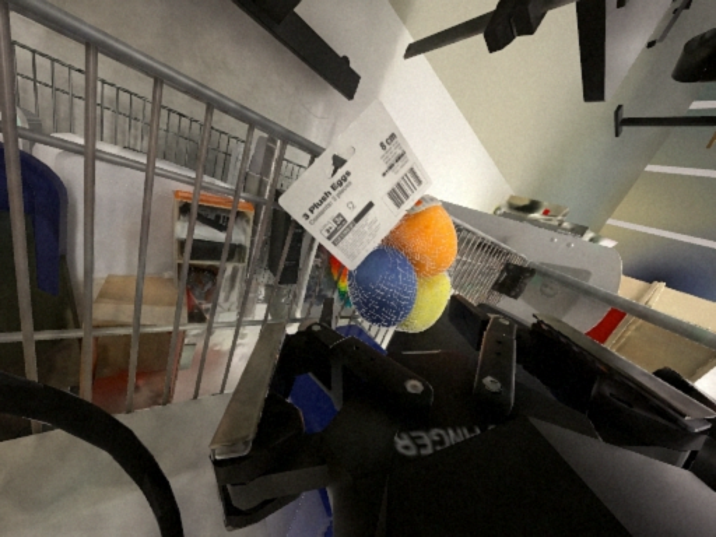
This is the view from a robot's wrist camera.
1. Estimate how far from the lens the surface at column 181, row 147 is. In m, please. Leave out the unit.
0.641
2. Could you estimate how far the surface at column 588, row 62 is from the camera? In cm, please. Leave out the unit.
24.4
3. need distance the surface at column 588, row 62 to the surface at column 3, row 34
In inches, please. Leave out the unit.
17.3
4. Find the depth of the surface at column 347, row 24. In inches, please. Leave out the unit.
28.6
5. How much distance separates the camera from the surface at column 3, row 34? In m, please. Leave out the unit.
0.076
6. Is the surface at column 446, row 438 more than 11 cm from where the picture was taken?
no
